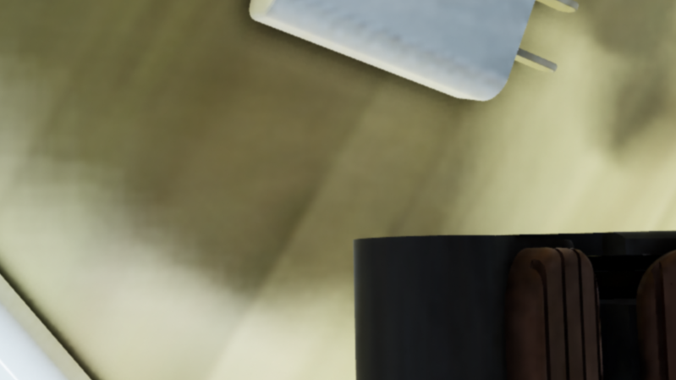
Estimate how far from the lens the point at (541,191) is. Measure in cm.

17.0 cm

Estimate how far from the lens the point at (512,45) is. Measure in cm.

13.5 cm

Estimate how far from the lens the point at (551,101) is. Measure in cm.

16.6 cm

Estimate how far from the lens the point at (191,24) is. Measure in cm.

13.9 cm

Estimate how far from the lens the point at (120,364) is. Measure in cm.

14.6 cm

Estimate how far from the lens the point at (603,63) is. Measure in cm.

16.9 cm

